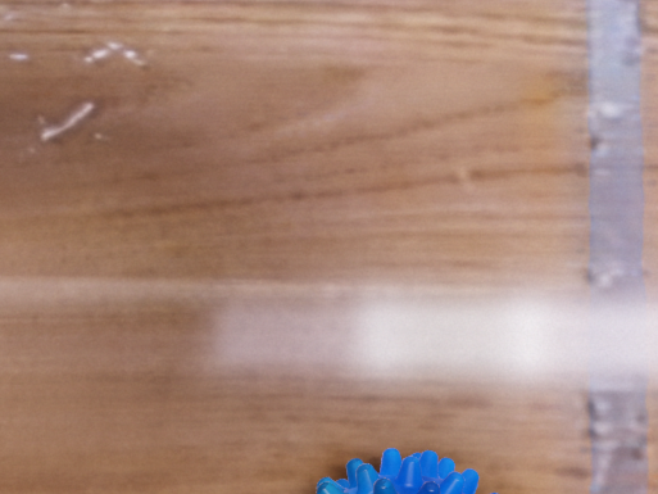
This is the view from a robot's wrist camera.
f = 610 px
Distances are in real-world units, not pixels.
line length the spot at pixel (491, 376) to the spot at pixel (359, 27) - 13.3 centimetres
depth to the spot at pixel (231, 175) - 22.7 centimetres
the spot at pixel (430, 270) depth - 20.5 centimetres
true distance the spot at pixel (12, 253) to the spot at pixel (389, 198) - 13.0 centimetres
